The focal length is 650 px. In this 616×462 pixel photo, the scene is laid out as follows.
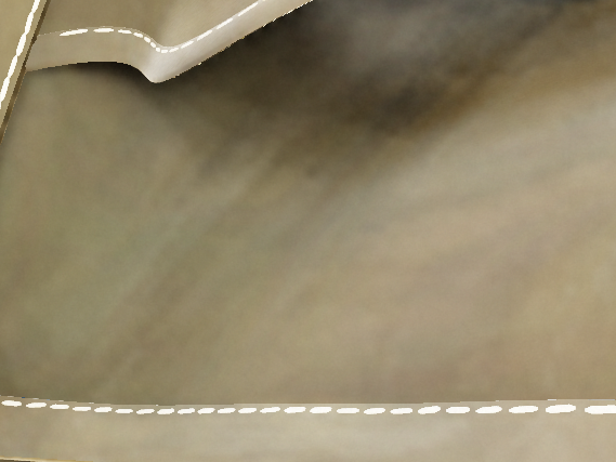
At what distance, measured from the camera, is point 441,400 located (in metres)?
0.082

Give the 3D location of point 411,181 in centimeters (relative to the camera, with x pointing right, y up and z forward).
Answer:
(2.0, 1.0, 12.4)

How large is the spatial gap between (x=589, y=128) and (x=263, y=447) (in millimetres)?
75

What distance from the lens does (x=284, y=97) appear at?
0.151 metres

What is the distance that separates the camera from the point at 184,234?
0.131m

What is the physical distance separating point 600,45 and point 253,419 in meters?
0.102

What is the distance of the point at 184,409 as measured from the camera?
0.102m

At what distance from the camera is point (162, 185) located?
135 mm

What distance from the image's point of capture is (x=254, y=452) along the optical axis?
9.0 centimetres

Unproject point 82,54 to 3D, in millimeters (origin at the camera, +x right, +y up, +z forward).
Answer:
(-48, 38, 137)

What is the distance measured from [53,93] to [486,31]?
0.331 feet

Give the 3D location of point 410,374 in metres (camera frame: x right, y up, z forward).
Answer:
(0.014, -0.020, 0.088)

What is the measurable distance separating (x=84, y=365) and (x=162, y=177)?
1.67 inches

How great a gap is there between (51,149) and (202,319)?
48mm

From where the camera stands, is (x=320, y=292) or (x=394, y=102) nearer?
(x=320, y=292)

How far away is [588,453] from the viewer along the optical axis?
69 mm

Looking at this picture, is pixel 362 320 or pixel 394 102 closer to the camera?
pixel 362 320

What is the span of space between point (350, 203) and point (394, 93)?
37 millimetres

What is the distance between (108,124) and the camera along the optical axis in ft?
0.449

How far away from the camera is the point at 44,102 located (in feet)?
0.438
